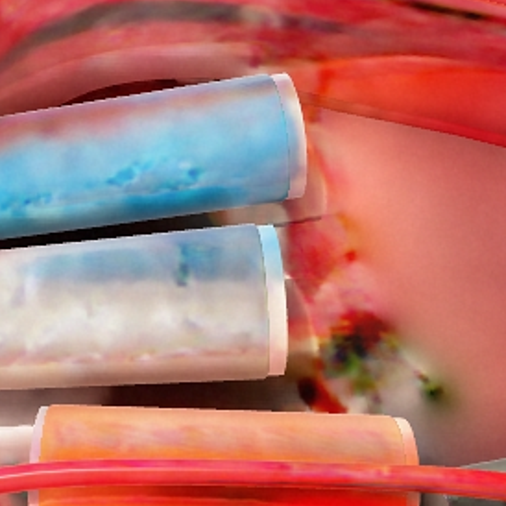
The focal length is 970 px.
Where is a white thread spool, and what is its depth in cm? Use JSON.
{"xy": [76, 303], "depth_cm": 13.3}
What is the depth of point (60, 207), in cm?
15.1
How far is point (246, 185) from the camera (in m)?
0.153
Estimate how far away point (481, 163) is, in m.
0.168
